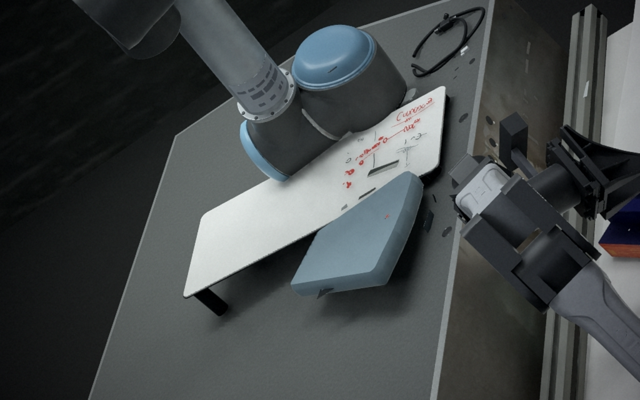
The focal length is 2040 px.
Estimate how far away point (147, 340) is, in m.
3.156
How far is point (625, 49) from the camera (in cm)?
307.5
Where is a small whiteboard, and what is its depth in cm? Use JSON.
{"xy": [239, 219], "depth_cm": 304.3}
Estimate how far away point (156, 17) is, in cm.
267.0
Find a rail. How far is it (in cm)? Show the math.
Location: (581, 46)
Edges: (567, 71), (604, 73)
Size in the image = √((604 − 567)² + (73 − 71)²) = 37 px
Real size ≈ 5.5 cm
Distance = focal length × real size / size in the image = 2040 × 5.5 / 37 = 303.2 cm
